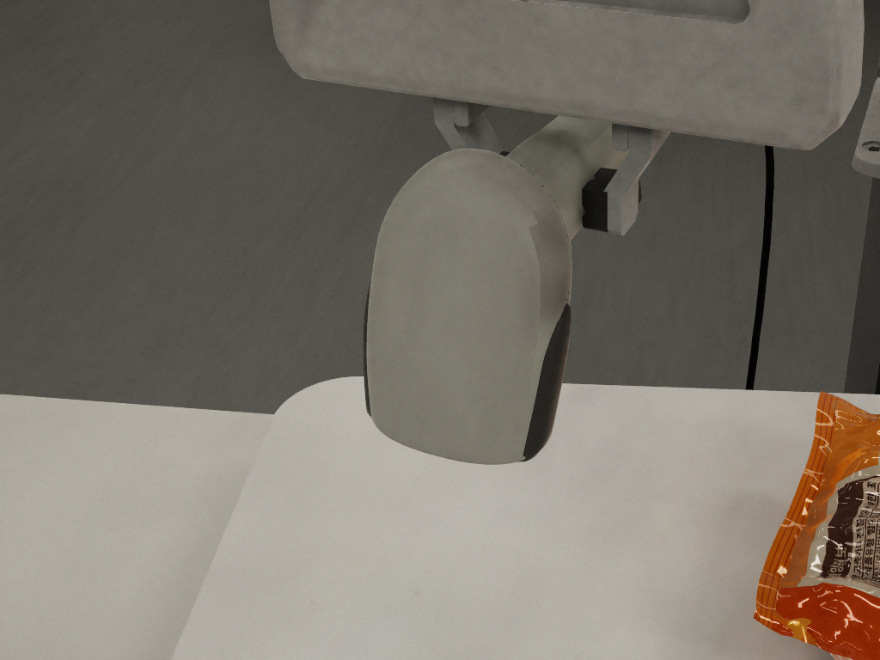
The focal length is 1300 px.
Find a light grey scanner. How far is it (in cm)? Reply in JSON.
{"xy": [451, 226], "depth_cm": 39.9}
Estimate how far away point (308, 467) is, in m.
0.641
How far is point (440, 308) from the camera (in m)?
0.405
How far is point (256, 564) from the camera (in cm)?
58.6
